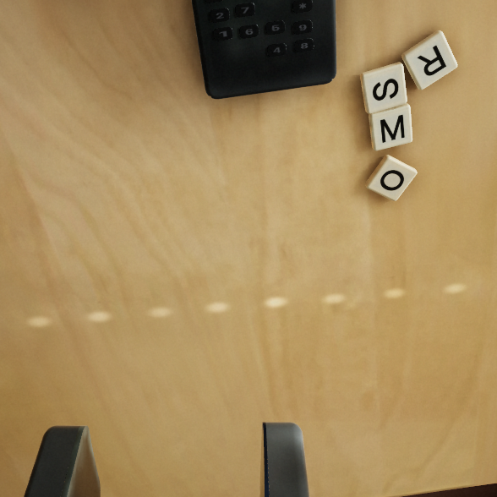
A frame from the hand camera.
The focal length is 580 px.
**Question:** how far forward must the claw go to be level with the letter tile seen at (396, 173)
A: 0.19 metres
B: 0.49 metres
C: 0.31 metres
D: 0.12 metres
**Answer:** A

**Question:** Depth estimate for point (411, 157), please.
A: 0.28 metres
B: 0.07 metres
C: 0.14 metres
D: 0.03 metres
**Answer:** A

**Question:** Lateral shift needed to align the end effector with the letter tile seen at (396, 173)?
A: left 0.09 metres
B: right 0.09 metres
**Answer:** B

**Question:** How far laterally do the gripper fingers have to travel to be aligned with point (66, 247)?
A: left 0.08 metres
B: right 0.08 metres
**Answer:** A

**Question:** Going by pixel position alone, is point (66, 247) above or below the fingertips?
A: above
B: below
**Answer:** A

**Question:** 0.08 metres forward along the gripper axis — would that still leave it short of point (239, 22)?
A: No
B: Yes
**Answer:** B

